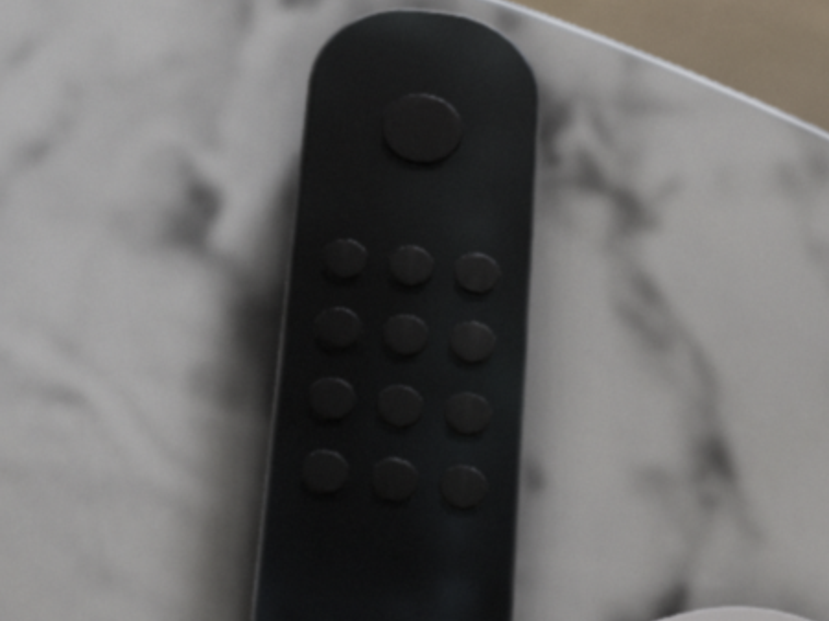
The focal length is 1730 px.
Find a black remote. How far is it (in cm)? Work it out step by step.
Position in the image: (430, 105)
Edges: (278, 366), (526, 380)
Size in the image = sqrt((526 - 278)^2 + (380 - 366)^2) = 248 px
Real size ≈ 3.6 cm
Distance = focal length * real size / size in the image = 1730 * 3.6 / 248 = 25.1 cm
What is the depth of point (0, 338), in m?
0.263
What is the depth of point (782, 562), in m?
0.259
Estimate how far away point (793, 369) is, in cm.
27.0
